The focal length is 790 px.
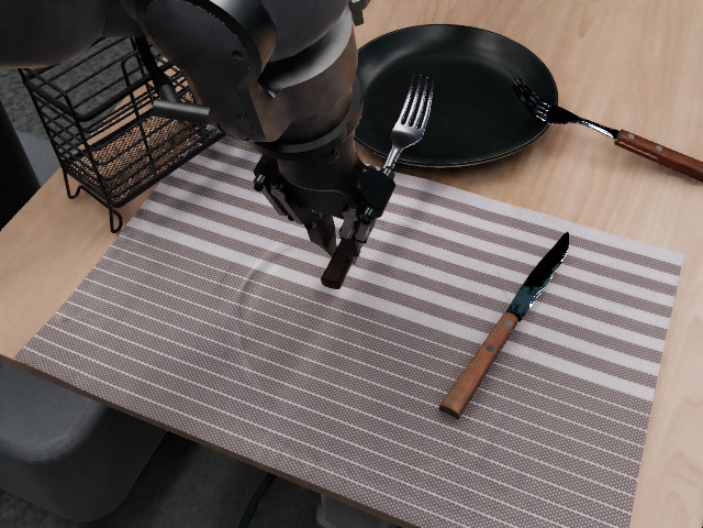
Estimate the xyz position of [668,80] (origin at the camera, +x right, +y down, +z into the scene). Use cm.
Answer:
(31.9, -18.4, 80.0)

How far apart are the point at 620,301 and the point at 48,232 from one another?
1.589 feet

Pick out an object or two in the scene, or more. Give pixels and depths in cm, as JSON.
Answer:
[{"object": "wooden handled utensil", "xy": [401, 133], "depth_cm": 67.0}, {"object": "wire cutlery basket", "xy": [158, 177], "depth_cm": 68.2}, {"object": "fork", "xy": [666, 155], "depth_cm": 70.2}, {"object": "knife", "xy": [492, 342], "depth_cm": 59.5}]

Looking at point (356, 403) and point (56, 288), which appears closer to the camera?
point (356, 403)

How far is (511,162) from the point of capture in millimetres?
733

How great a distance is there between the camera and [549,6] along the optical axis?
2.916 feet

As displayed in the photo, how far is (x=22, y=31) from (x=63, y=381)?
0.35 metres

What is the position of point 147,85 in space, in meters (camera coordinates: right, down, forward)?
(-0.185, -0.162, 0.721)

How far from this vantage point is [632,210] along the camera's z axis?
0.69 m

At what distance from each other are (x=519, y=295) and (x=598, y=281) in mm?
69

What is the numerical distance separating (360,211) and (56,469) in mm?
642

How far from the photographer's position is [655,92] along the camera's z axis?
2.589ft

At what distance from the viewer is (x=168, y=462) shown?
3.933 ft

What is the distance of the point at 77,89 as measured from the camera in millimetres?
1772

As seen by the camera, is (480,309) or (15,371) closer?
(480,309)

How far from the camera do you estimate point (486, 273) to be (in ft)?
2.13

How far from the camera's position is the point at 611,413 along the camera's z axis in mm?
566

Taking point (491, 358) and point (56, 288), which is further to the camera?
point (56, 288)
